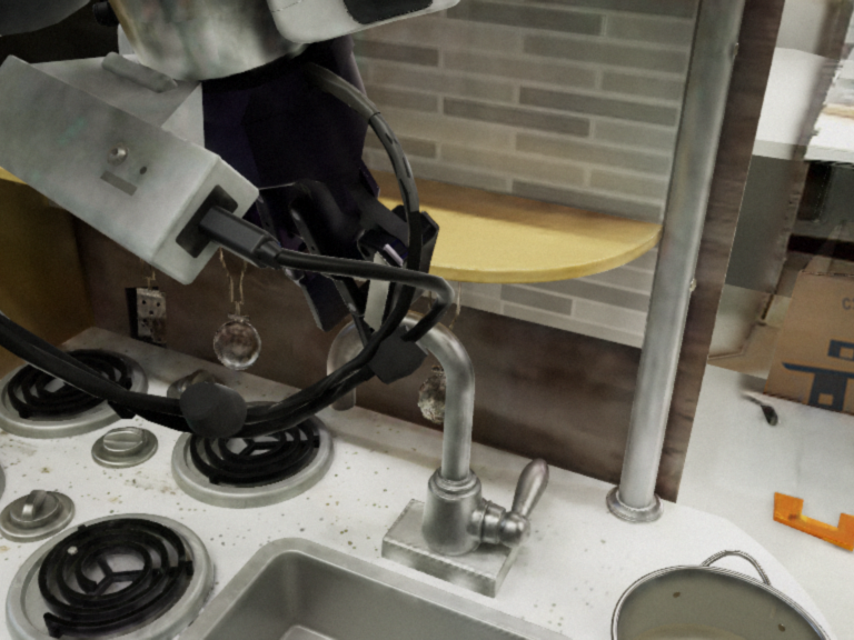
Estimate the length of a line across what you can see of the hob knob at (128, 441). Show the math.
True span ≈ 3.5 cm
Endpoints: (103, 441), (146, 441)
Span in pixels = 146 − 103 = 43 px
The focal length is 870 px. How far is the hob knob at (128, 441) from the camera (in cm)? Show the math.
Depth = focal length × true span ÷ span in pixels = 870 × 3.5 ÷ 43 = 70.8 cm
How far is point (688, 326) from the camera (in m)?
0.633
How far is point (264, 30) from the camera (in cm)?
29.1
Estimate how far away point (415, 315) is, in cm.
56.2
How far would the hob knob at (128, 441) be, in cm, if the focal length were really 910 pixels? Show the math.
Depth = focal length × true span ÷ span in pixels = 910 × 3.5 ÷ 43 = 74.1 cm
